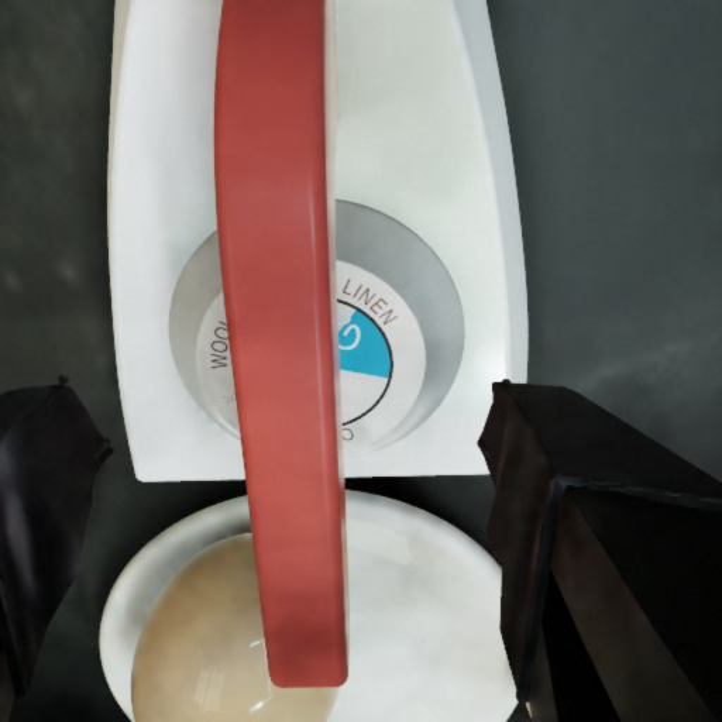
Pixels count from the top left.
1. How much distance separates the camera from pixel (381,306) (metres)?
0.121 m
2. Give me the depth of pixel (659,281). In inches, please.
6.2 in
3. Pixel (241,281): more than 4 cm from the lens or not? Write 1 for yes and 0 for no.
1
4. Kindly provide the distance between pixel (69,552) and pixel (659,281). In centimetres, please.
11.7 cm
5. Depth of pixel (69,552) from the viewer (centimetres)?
8.9 cm
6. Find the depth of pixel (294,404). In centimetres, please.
8.1 cm
